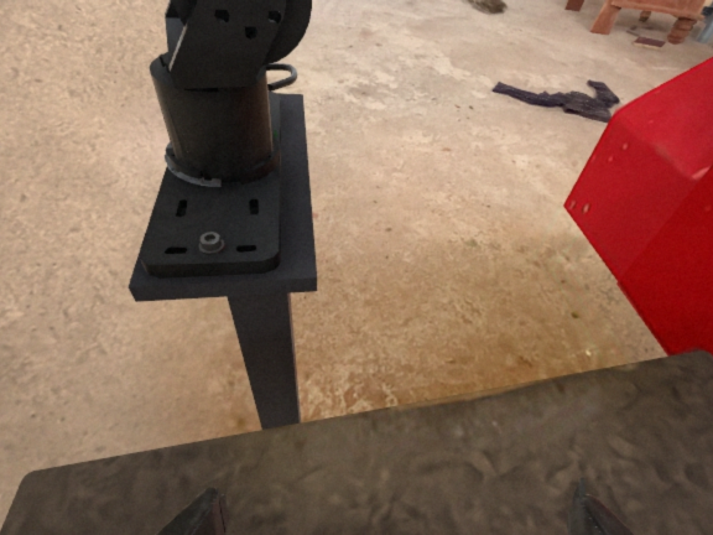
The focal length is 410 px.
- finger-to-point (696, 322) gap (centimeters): 37.0
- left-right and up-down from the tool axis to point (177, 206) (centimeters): left 13.2, up 2.4
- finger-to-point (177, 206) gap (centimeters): 21.2
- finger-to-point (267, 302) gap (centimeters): 30.0
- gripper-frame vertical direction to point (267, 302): down
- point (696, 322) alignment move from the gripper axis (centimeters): right 25.3, down 9.8
